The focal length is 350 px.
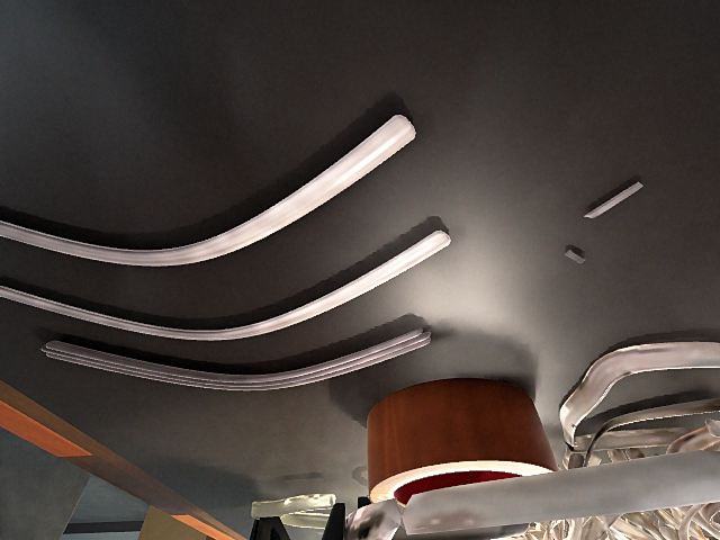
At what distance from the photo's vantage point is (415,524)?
6.5 cm

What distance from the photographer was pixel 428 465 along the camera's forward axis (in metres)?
0.16

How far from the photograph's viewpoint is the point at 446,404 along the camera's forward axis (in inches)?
6.97

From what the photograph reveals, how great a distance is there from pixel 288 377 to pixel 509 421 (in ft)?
0.36

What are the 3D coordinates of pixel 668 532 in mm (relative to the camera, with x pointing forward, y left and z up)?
(245, -214, -182)

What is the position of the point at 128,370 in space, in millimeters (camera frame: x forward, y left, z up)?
(169, 111, -48)

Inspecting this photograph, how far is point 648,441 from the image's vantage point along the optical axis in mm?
228

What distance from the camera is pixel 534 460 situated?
6.40 inches

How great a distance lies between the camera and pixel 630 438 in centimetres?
23.1

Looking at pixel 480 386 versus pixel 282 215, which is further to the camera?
pixel 480 386

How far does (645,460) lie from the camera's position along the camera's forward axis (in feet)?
0.20

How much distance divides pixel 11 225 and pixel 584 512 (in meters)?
0.17

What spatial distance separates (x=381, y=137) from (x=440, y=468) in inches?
5.85

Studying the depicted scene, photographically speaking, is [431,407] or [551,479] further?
[431,407]

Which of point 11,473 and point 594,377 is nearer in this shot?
point 594,377

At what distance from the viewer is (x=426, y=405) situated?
0.18 m

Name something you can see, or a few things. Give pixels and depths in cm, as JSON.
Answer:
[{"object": "small scrap", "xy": [612, 201], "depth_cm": 11.2}]

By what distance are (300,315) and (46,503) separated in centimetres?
43.1
